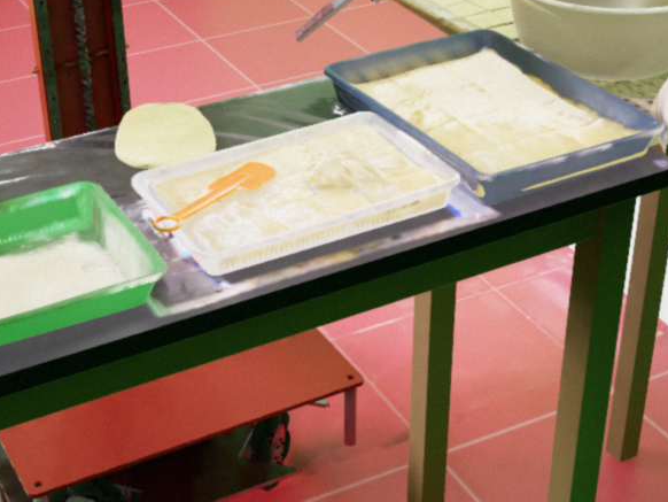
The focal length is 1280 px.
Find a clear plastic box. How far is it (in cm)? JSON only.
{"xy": [411, 152], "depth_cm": 141.7}
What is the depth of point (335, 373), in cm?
207.4
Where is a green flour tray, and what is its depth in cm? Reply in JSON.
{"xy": [48, 286], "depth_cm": 124.6}
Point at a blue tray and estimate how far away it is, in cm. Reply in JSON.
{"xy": [413, 53], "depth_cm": 163.0}
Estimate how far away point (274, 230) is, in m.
1.293
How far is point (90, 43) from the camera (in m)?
2.052
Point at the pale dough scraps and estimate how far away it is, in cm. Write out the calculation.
Location: (366, 176)
Endpoints: (304, 161), (381, 173)
Apparent size = √((381 − 304)² + (173 − 161)²) = 78 px
Real size ≈ 8.5 cm
Distance = focal length × real size ÷ apparent size = 1280 × 8.5 ÷ 78 = 139.5 cm
